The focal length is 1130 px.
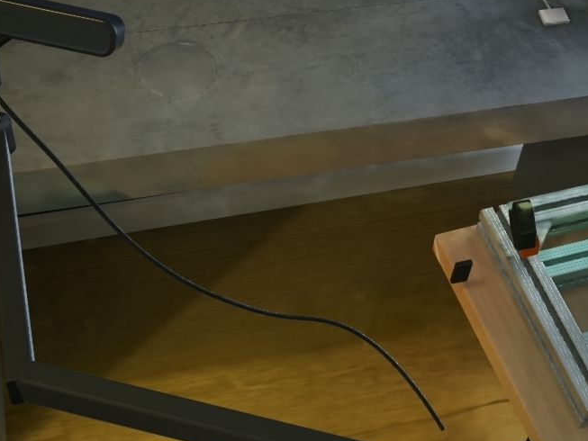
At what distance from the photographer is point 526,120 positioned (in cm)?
154.3

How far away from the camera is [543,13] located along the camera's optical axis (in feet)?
5.308

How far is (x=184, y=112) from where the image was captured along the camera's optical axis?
1478 millimetres

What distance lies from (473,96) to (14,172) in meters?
0.607

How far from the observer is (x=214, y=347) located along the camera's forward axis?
2.133 metres

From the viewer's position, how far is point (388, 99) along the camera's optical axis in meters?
1.509

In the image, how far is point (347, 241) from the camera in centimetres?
229.9

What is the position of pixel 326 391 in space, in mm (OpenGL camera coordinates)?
(60, -317, -2086)

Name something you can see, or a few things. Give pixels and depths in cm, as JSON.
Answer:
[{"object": "white rectangular block", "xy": [551, 17], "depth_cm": 161.3}]

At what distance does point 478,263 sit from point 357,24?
455 mm

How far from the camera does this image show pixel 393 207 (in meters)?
2.358

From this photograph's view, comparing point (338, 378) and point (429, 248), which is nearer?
point (338, 378)

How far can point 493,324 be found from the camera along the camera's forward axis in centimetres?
124.9

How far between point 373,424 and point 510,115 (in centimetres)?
74.7

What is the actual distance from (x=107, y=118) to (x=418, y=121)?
0.407 m

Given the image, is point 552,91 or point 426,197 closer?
point 552,91

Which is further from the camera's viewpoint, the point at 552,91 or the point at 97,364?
the point at 97,364

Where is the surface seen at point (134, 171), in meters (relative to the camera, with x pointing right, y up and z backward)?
(-0.204, 0.063, -1.451)
